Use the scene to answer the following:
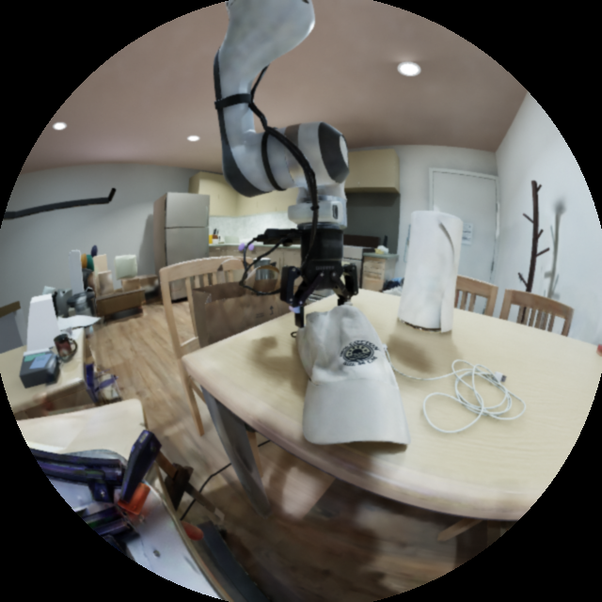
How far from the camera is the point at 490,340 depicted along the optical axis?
399 millimetres

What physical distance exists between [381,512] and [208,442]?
883 millimetres

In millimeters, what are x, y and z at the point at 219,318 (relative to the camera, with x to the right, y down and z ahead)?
(-184, 39, 457)

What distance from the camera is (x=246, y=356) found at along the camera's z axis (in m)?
0.352

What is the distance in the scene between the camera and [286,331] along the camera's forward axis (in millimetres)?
457

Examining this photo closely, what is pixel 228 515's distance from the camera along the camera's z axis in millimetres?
494

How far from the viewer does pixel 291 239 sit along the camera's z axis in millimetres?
402

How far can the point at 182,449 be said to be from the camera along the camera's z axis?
0.775m

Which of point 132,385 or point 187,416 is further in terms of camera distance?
point 132,385

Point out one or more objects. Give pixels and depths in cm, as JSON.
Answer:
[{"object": "white charging cable", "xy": [498, 377], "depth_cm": 24.3}, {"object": "chair", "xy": [540, 303], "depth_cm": 55.3}, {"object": "white paper towel roll", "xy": [441, 257], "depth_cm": 41.0}, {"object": "off-white cap", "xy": [336, 417], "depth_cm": 17.5}]

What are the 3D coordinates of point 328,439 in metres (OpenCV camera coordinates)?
(0.024, 0.120, 0.157)

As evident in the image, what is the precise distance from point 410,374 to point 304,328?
0.205 m

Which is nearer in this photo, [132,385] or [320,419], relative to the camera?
[320,419]

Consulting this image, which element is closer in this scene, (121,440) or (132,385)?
(121,440)

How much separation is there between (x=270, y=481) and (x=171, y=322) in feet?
2.610

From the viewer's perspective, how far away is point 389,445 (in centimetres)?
17.9

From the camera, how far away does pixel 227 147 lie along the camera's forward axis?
230 millimetres

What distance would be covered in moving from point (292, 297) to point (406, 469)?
28.1 centimetres
